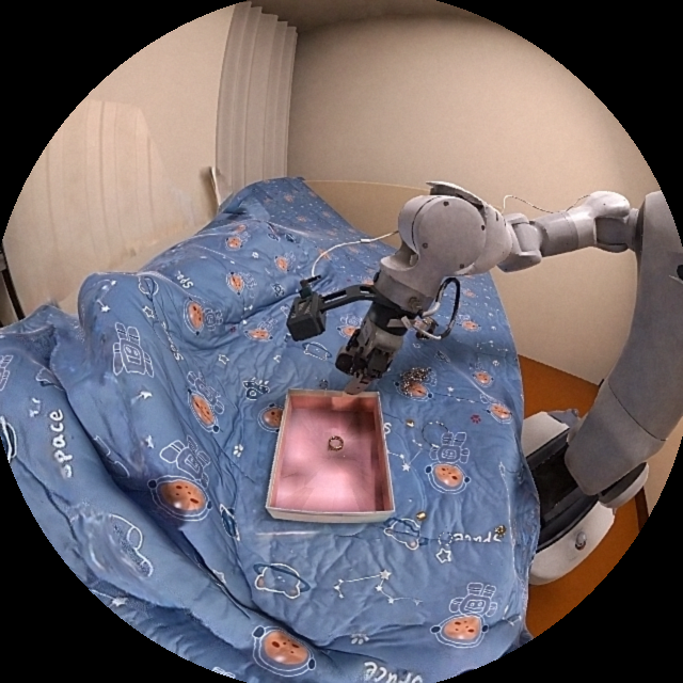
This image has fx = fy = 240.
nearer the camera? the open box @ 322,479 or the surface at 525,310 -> the open box @ 322,479
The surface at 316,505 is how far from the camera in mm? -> 276 millimeters
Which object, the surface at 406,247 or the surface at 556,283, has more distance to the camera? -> the surface at 556,283
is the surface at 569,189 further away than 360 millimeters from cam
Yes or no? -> yes
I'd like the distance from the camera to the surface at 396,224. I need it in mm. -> 1560 millimeters
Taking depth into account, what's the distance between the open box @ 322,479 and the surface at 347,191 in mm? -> 1822 millimeters
